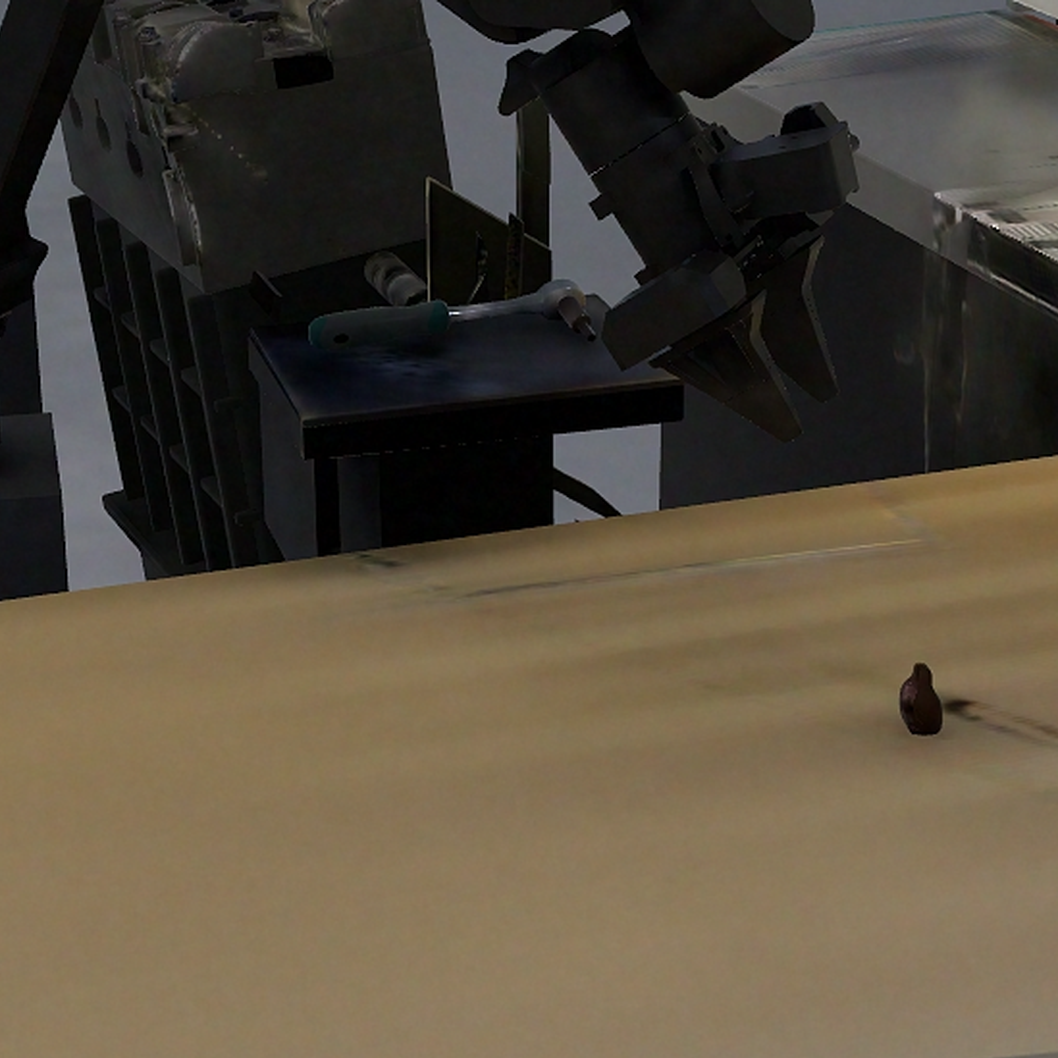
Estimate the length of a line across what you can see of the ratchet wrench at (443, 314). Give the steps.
True span ≈ 15.1 cm
Opposite edges: (316, 319), (583, 309)
Apparent span = √((583 − 316)² + (319 − 309)²) = 267 px
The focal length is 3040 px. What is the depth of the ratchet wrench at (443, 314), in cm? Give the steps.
Distance = focal length × true span / apparent span = 3040 × 15.1 / 267 = 171.9 cm
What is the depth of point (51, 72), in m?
1.628
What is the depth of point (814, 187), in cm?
140.5
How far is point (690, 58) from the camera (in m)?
1.401
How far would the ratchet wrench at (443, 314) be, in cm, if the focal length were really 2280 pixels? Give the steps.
Distance = focal length × true span / apparent span = 2280 × 15.1 / 267 = 128.9 cm
